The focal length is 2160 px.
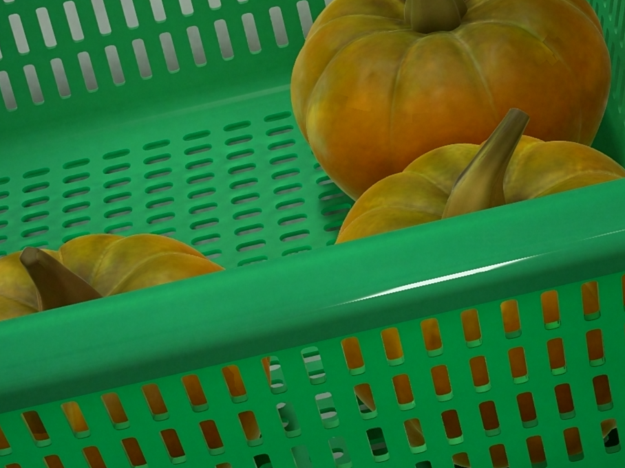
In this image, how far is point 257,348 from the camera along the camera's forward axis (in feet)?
1.256

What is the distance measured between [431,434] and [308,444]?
2.6 centimetres

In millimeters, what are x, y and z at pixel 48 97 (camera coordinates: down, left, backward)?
(-39, 76, -618)

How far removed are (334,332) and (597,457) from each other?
9.9 cm

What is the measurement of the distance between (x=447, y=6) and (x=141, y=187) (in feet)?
0.367

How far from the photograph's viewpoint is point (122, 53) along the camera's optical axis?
0.614m

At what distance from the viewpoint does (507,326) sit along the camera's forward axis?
444 millimetres

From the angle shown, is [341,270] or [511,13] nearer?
[341,270]

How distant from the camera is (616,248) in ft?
1.242

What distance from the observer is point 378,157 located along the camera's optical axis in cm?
52.1

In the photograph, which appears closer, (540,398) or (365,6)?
(540,398)

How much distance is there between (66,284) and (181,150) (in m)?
0.148

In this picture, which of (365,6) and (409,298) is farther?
(365,6)

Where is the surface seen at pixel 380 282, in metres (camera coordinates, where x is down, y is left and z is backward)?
(0.009, -0.012, -0.382)

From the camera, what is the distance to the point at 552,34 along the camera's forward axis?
1.717 ft

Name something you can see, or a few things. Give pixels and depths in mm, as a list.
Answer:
- green plastic basket [58, 132]: 622 mm

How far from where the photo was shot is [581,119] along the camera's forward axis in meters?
0.530

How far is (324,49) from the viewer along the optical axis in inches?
21.08
